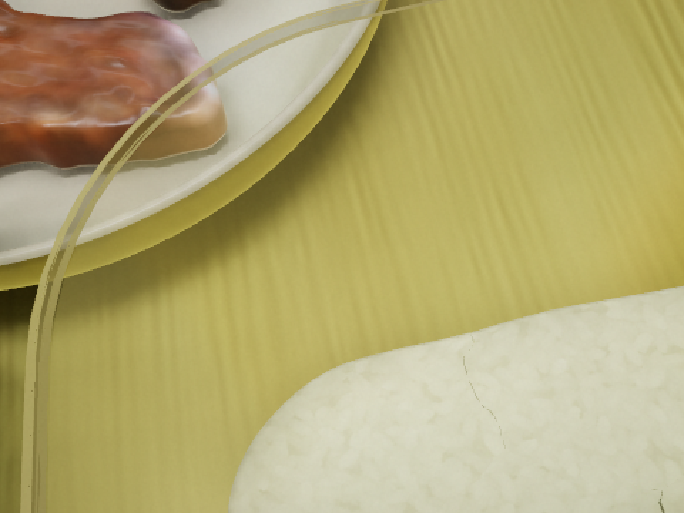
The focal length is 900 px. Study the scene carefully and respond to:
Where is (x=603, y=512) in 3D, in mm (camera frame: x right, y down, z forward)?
(42, 42, 149)

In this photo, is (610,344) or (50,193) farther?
(50,193)

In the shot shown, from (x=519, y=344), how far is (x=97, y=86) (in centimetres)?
11.6

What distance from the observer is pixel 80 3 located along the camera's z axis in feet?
0.812

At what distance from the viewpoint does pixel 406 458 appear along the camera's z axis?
0.513ft

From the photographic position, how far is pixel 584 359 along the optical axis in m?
0.165

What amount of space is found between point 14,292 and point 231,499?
0.090 m

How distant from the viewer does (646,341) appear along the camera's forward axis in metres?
0.167

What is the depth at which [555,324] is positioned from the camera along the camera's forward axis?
17.0cm

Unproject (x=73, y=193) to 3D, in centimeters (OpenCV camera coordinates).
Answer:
(-6.6, -1.6, 21.9)

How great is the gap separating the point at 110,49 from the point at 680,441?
155mm

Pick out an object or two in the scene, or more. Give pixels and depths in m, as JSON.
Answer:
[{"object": "white rounded slab", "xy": [385, 419], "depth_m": 0.163}]

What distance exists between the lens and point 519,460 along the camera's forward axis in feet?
0.505

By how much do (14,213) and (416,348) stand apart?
0.356 ft

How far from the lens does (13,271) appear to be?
0.595 ft

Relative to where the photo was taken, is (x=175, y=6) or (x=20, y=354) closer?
(x=20, y=354)

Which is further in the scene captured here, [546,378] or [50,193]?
[50,193]

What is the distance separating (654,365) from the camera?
164 mm
